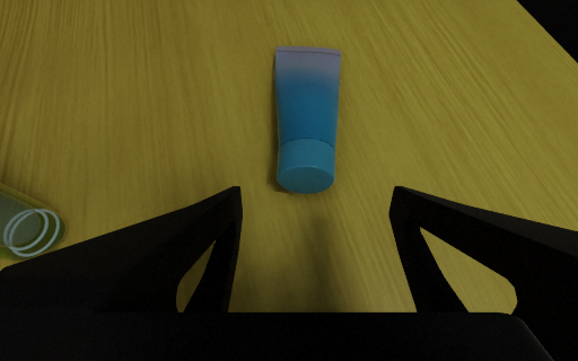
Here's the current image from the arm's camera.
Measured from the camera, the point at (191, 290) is 16.1cm away.
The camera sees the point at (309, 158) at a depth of 15.7cm.
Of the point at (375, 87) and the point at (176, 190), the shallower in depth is the point at (176, 190).
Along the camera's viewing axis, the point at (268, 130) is 20.7cm out.
